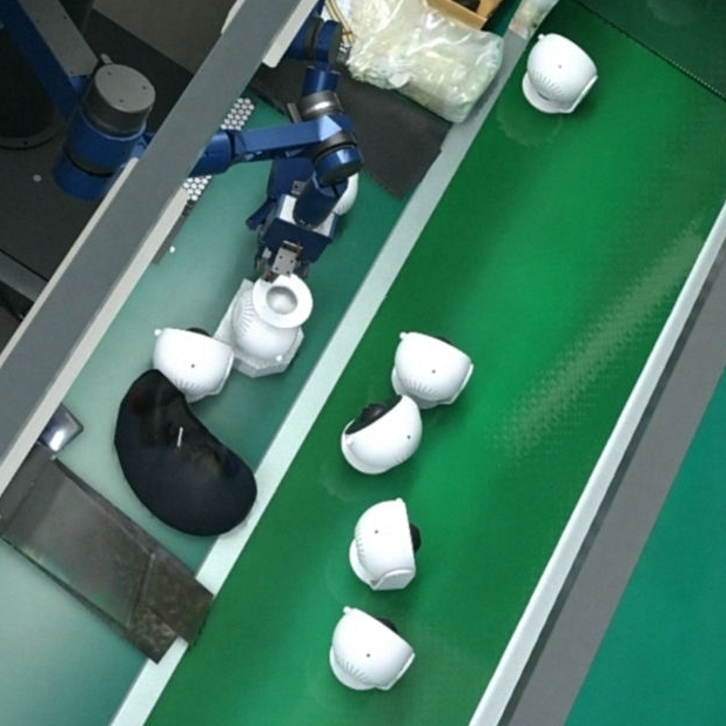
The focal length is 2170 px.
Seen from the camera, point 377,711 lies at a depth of 9.8 feet.
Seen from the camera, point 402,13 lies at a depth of 11.1 feet.
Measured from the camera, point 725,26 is 12.0 feet away.
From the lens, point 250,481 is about 9.8 feet away.
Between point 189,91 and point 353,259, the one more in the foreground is point 189,91.
